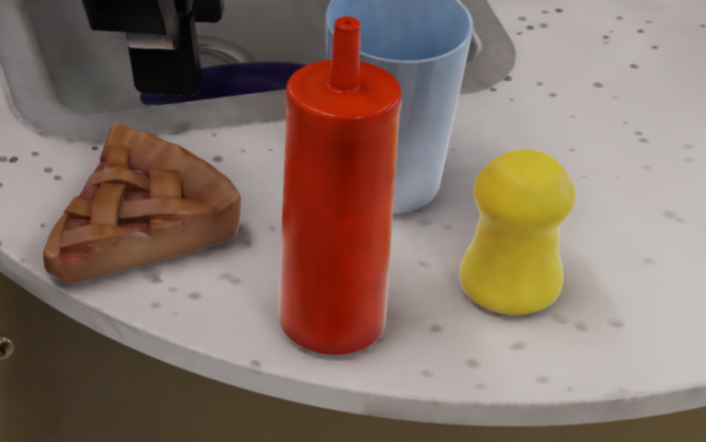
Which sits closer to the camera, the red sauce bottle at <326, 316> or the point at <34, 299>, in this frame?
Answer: the red sauce bottle at <326, 316>
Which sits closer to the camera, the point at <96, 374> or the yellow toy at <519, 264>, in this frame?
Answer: the yellow toy at <519, 264>
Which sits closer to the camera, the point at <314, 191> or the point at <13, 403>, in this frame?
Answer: the point at <314, 191>
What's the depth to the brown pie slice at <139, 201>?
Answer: 803 millimeters
